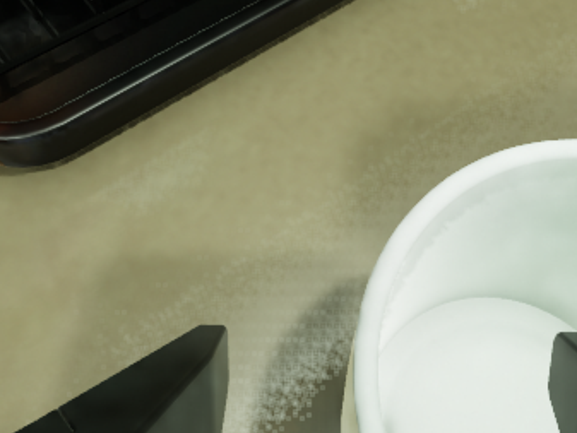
* **estimated 3D distance, the surface at (481, 24) to the surface at (571, 363):** 161 mm.
* **the surface at (130, 148) distance from lens:** 205 mm.
* **the surface at (571, 363) camera distance:** 98 mm.
* **farther from lens, the surface at (231, 17) or the surface at (481, 24):** The surface at (481, 24).
* **lens-to-surface at (14, 343) distance:** 181 mm.
* **camera-to-surface at (50, 84) distance:** 205 mm.
* **range to the surface at (0, 175):** 199 mm.
